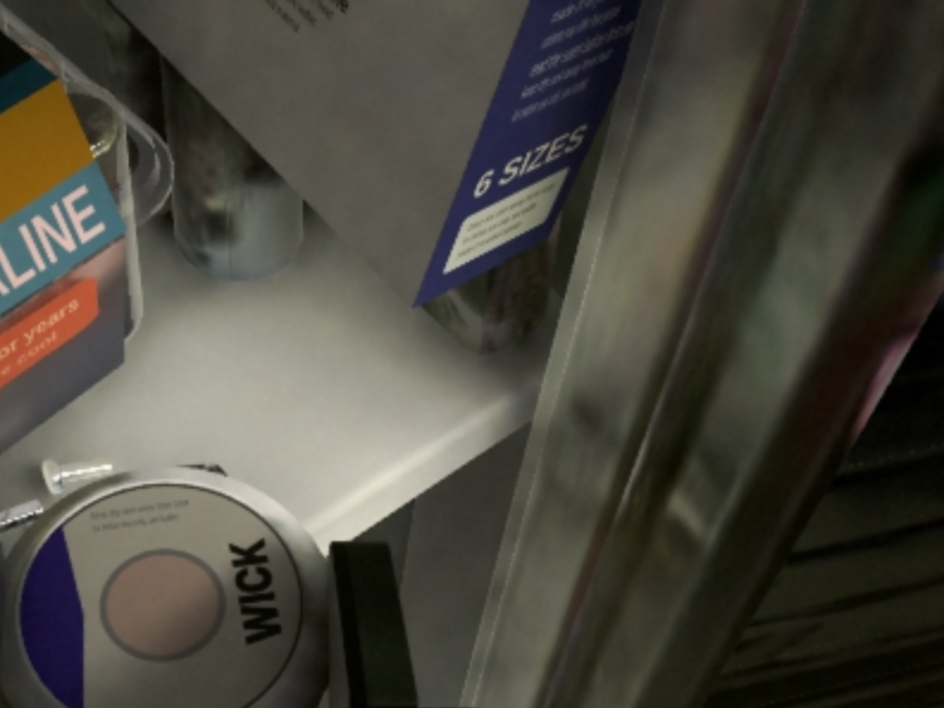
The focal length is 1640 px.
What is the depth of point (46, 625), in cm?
19.9
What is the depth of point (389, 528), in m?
0.420
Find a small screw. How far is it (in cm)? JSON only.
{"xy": [51, 475], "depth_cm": 26.0}
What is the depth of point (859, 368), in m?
0.203
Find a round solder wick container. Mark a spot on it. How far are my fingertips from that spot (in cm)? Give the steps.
Where the fingertips would meet: at (162, 590), depth ≈ 20.5 cm
Round solder wick container: at (137, 661), depth ≈ 19.7 cm
Forward = object depth - fingertip depth = 19.7 - 20.5 = -0.8 cm
Right of the fingertips ≈ -0.3 cm
Down from the fingertips ≈ 0.8 cm
Distance = √(forward² + right² + down²) = √((-0.8)² + (-0.3)² + 0.8²) = 1.2 cm
